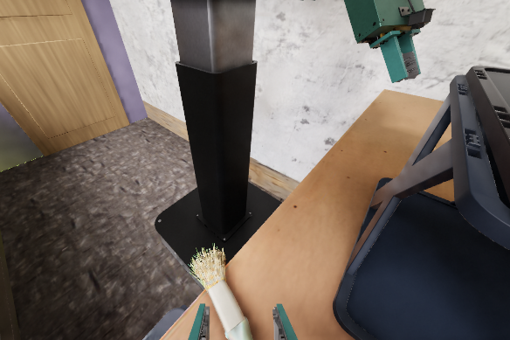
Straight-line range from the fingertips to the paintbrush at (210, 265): 7.4 cm.
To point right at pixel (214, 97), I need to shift 4.4 cm left and 25.7 cm up.
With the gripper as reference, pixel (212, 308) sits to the left.
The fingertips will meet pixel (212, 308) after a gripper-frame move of 2.6 cm left, 2.9 cm down and 5.3 cm forward.
